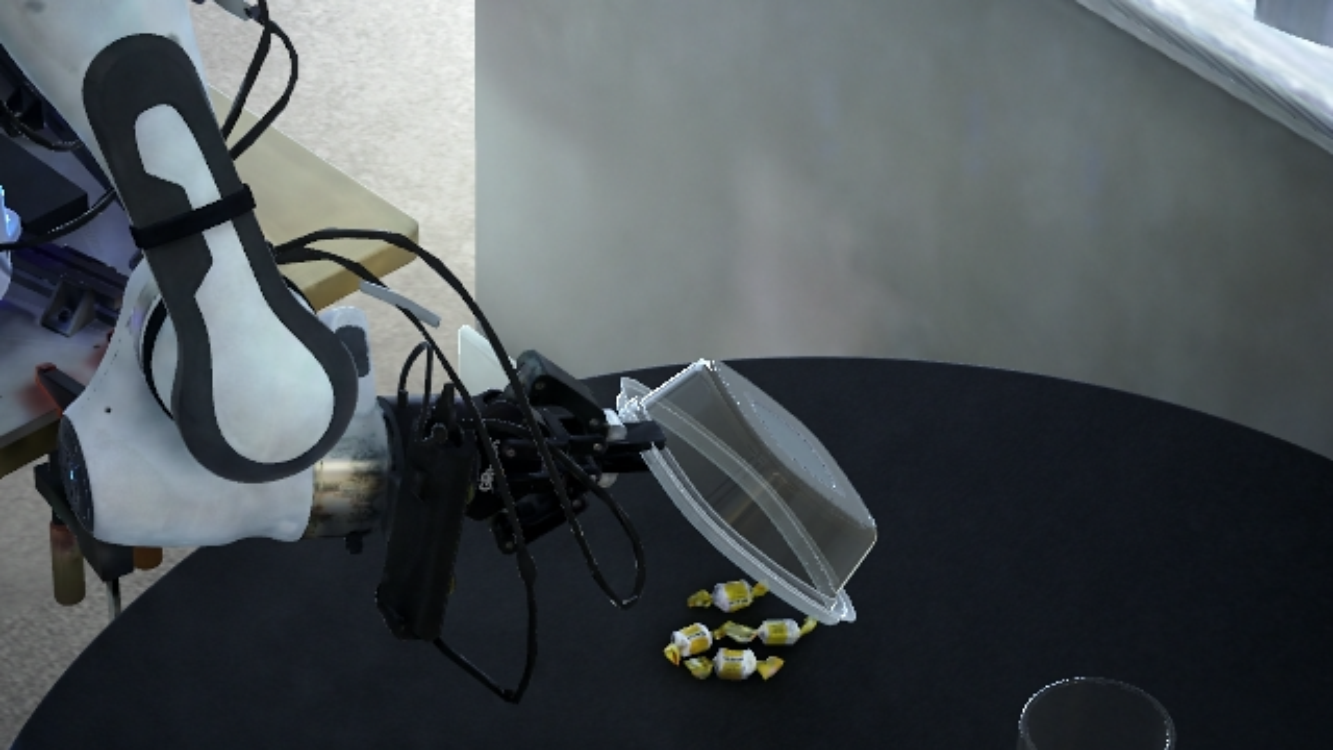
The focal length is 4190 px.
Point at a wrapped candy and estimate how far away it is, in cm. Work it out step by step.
Pixel: (742, 634)
Opposite edges: (727, 633), (809, 629)
Span in pixels = sqrt((809 - 727)**2 + (633 - 629)**2) = 82 px
True span ~ 5.2 cm
Depth = focal length * true span / span in pixels = 4190 * 5.2 / 82 = 265.7 cm
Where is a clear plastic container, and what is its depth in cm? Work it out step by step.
Pixel: (775, 478)
Opposite edges: (660, 386), (850, 576)
Span in pixels = sqrt((850 - 660)**2 + (576 - 386)**2) = 269 px
True span ~ 16.3 cm
Depth = focal length * true span / span in pixels = 4190 * 16.3 / 269 = 253.9 cm
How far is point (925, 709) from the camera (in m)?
2.572
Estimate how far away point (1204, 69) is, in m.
2.962
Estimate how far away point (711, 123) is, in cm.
348.1
